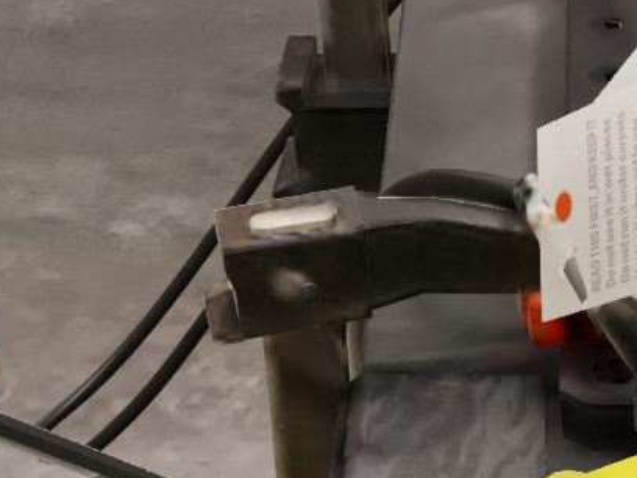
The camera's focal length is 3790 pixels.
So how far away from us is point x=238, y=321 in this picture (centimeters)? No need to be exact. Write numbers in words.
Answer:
Eighty-four centimetres.
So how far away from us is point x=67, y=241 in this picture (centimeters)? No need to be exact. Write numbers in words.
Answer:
Two hundred thirty-one centimetres.
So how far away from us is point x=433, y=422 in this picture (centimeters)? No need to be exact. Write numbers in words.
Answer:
Eighty-five centimetres.
